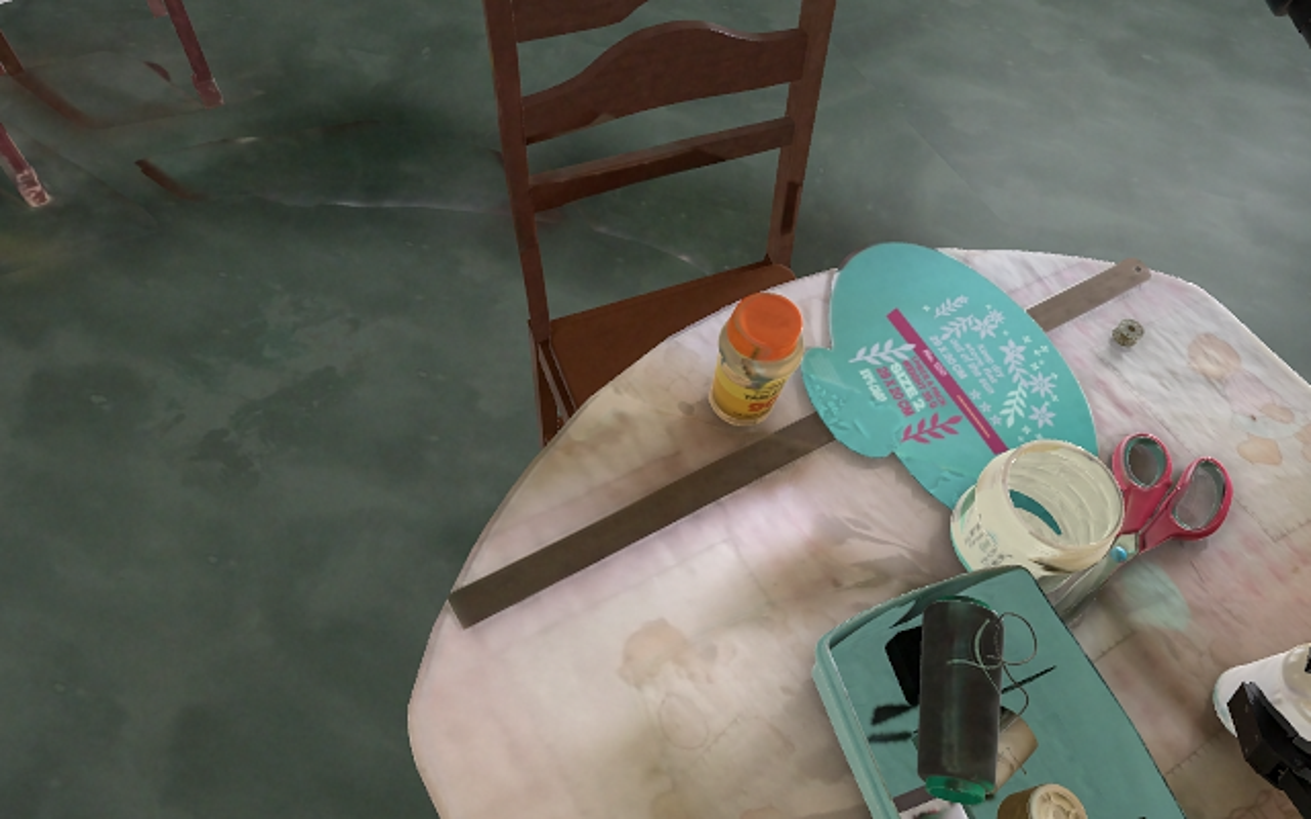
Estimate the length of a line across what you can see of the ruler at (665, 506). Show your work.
Real size ≈ 30.4 cm
Edges: (455, 612), (827, 426)
Apparent size = √((827 - 455)² + (612 - 426)²) = 416 px
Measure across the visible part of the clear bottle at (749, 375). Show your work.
Real size ≈ 5.0 cm
Edges: (715, 369), (784, 382)
Apparent size = √((784 - 715)² + (382 - 369)²) = 70 px
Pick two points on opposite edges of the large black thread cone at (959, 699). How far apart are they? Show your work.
Real size ≈ 11.7 cm
Edges: (955, 802), (964, 596)
Apparent size = √((964 - 955)² + (802 - 596)²) = 206 px
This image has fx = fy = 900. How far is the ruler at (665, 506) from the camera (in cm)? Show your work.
Distance = focal length · real size / apparent size = 900 · 30.4 / 416 = 65.8 cm
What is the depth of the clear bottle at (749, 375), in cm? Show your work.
Distance = focal length · real size / apparent size = 900 · 5.0 / 70 = 64.3 cm
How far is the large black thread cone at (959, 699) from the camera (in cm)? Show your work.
Distance = focal length · real size / apparent size = 900 · 11.7 / 206 = 51.1 cm
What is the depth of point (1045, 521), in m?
0.658
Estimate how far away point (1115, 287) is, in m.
0.775
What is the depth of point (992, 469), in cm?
60.1
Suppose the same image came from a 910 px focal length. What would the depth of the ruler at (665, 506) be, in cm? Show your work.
Distance = focal length · real size / apparent size = 910 · 30.4 / 416 = 66.5 cm
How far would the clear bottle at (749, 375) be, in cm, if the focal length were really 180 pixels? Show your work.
Distance = focal length · real size / apparent size = 180 · 5.0 / 70 = 12.9 cm
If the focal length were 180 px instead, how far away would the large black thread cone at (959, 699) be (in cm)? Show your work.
Distance = focal length · real size / apparent size = 180 · 11.7 / 206 = 10.2 cm
